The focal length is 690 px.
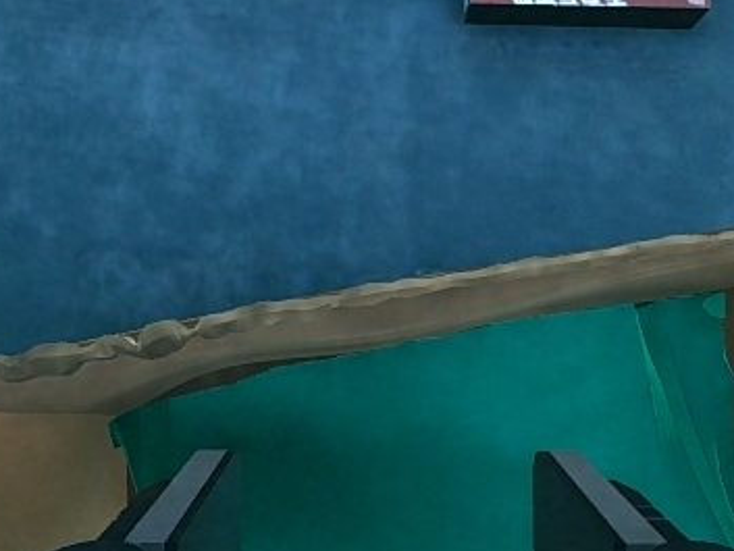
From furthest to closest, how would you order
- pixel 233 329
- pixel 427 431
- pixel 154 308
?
pixel 154 308
pixel 427 431
pixel 233 329

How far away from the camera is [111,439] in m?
0.244

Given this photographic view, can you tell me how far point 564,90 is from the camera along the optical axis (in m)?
0.276

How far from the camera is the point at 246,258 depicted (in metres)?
0.269

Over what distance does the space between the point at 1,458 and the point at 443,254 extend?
0.162 meters

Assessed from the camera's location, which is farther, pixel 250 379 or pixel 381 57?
pixel 381 57

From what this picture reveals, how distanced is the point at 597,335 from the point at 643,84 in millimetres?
123

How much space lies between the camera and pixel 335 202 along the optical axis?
27.2 cm

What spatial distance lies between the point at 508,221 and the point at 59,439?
0.173m

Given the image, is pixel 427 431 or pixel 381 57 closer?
pixel 427 431

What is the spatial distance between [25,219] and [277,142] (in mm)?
104

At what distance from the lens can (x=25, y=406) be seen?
172 millimetres

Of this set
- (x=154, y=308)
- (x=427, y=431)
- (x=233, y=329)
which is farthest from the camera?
(x=154, y=308)

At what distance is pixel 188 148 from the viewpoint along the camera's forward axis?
27.5 cm

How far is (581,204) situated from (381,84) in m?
0.094

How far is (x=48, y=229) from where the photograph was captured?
0.891ft

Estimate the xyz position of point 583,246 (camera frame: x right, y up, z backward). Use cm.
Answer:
(8.5, 1.2, -26.9)

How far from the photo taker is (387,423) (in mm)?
212

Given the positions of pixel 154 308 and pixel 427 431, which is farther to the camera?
pixel 154 308

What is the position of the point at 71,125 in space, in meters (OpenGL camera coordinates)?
(-0.120, 0.062, -0.277)

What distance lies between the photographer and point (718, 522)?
0.219m

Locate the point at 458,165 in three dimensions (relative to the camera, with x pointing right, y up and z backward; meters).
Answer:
(0.037, 0.045, -0.273)

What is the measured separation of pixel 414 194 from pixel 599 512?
7.49 inches
